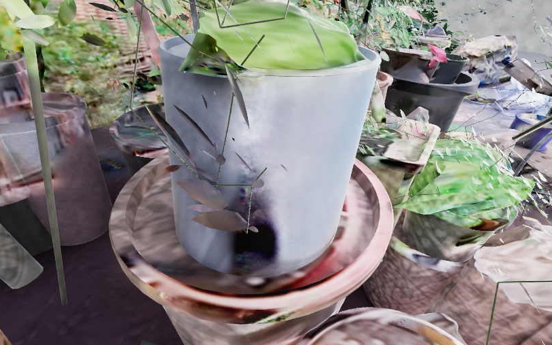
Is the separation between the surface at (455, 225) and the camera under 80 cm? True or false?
true
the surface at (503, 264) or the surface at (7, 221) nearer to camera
the surface at (503, 264)
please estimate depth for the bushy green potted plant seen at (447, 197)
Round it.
34 cm
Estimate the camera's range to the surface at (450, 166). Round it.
34 cm
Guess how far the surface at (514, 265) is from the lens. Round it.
33 cm
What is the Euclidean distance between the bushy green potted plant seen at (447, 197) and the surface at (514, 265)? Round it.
11 cm
